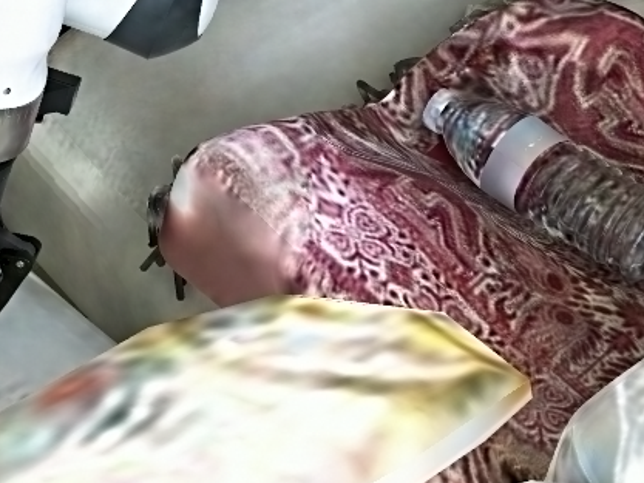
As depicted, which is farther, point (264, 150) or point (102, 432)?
point (264, 150)

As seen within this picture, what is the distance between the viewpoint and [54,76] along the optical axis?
10.370 feet

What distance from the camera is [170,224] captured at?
320.0 centimetres

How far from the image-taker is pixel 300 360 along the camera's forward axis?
2.709m

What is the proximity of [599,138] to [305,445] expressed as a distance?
2.374ft

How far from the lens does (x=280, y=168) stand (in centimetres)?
315.5

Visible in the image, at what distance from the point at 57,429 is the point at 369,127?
2.130ft

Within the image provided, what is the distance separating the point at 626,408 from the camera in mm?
2752

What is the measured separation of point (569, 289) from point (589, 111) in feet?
0.643

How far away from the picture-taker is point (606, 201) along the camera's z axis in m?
3.192

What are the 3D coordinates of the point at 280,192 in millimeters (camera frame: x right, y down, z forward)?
(-28, -33, 3147)

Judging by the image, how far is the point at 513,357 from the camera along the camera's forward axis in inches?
122.57

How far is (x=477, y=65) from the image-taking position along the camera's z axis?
3.345m

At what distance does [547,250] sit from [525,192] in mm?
46

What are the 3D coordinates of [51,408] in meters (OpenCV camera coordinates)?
(-0.154, 0.095, 2.691)

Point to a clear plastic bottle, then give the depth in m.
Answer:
[595,190], 3.197 m

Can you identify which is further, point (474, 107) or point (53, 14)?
point (474, 107)

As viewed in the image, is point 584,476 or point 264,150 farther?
point 264,150
